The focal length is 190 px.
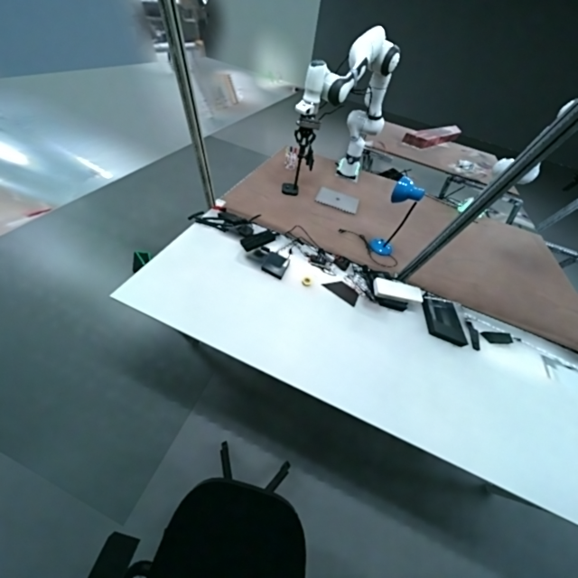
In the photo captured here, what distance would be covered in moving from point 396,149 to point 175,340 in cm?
304.5

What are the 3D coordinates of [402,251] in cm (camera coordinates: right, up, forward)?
(71.9, 23.8, 118.6)

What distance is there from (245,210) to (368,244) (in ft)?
2.613

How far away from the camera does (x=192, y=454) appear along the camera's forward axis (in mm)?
1067

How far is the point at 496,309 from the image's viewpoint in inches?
40.51

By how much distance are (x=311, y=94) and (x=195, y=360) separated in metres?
1.722

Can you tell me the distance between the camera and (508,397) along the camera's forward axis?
0.770 meters

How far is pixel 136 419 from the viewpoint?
1.115 meters

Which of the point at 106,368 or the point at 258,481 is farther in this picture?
the point at 106,368

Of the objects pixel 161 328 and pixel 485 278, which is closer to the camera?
pixel 485 278

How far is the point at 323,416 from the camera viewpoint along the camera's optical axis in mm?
1257

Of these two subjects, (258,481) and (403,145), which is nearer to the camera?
(258,481)

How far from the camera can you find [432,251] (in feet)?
2.782

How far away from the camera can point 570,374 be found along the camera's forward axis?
0.872 m

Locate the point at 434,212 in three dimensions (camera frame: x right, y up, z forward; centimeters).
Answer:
(117.9, 61.7, 151.2)

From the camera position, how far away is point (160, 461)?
1.035 meters

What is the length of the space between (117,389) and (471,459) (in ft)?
5.862
